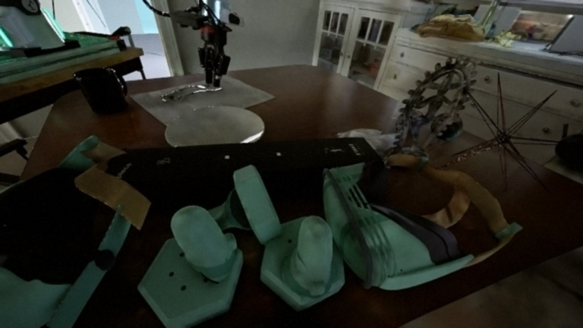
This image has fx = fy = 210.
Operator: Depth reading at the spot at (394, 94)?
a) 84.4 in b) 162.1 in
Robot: a
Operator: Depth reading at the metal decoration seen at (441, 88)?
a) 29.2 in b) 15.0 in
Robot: b
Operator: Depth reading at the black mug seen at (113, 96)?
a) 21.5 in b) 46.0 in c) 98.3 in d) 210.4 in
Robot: a
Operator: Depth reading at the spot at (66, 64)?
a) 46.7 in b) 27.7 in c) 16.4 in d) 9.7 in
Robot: b
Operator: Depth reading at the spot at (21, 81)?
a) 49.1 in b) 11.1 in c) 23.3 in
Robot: c
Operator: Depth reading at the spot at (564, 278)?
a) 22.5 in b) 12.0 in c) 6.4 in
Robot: b
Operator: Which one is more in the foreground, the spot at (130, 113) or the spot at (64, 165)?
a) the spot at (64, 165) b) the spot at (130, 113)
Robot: a
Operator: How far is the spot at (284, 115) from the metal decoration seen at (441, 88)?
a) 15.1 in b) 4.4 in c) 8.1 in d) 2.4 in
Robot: a
